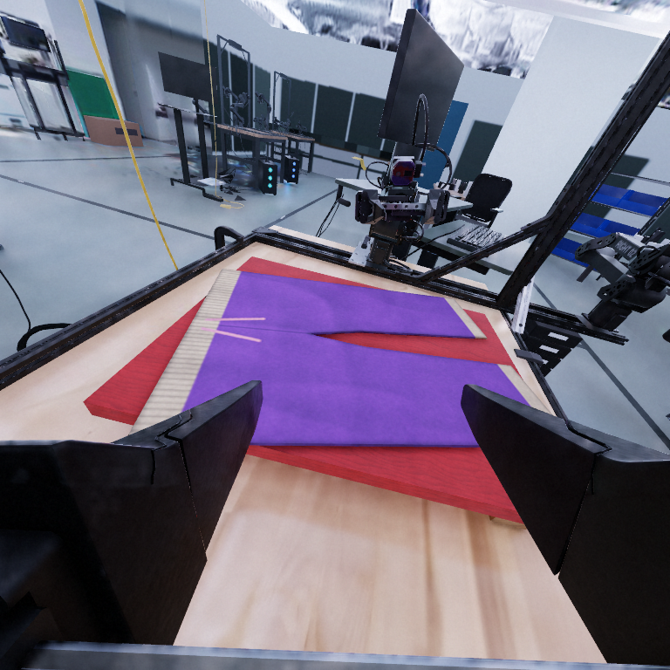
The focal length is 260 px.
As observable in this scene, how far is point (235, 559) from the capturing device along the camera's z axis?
0.220m

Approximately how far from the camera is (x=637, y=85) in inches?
17.50

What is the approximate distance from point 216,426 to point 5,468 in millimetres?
39

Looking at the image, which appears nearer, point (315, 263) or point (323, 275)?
point (323, 275)

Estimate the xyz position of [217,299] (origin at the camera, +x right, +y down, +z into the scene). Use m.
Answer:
(-0.167, -0.050, 0.368)

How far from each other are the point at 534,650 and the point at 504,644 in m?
0.025

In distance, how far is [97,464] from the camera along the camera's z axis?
4.0 centimetres

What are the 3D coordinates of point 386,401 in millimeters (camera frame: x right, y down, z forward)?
(55, 72, 281)

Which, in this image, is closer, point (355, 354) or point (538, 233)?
point (355, 354)

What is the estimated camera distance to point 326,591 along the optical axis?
21.5 centimetres

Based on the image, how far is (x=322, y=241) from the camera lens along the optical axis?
876 millimetres

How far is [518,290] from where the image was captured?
0.669 m

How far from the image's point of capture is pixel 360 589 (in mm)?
221

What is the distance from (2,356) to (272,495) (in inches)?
70.93

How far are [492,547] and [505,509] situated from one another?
0.263 ft

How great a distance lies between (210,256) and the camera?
60.3cm

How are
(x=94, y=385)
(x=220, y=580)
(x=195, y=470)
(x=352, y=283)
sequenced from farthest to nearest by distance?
(x=352, y=283), (x=94, y=385), (x=220, y=580), (x=195, y=470)
